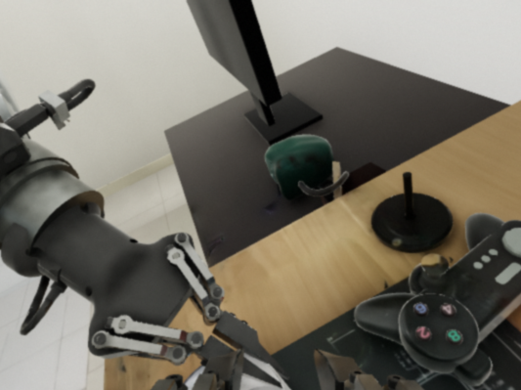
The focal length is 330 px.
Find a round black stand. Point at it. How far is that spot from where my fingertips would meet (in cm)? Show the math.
Where the fingertips would meet: at (278, 354), depth ≈ 18.4 cm
Round black stand: at (427, 219), depth ≈ 34.4 cm
Forward = object depth - fingertip depth = 34.4 - 18.4 = 16.0 cm
Right of the fingertips ≈ 16.0 cm
Down from the fingertips ≈ -6.4 cm
Total distance = sqrt(forward^2 + right^2 + down^2) = sqrt(16.0^2 + 16.0^2 + (-6.4)^2) = 23.5 cm
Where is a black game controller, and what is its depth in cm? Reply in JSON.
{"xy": [471, 286], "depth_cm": 24.8}
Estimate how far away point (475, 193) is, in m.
0.36
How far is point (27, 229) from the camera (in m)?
0.20
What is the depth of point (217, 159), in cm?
77.2
